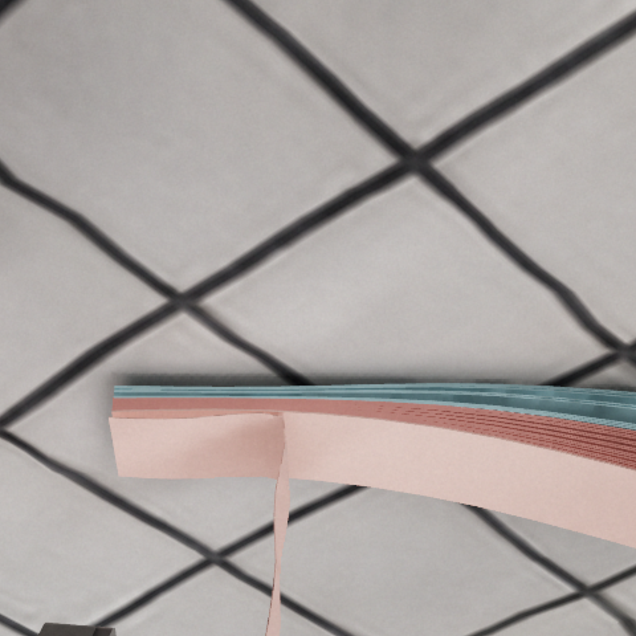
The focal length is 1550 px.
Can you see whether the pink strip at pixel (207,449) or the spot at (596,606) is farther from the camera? the spot at (596,606)
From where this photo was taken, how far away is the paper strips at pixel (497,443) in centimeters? 20.9 cm
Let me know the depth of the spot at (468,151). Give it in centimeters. 18.3 cm
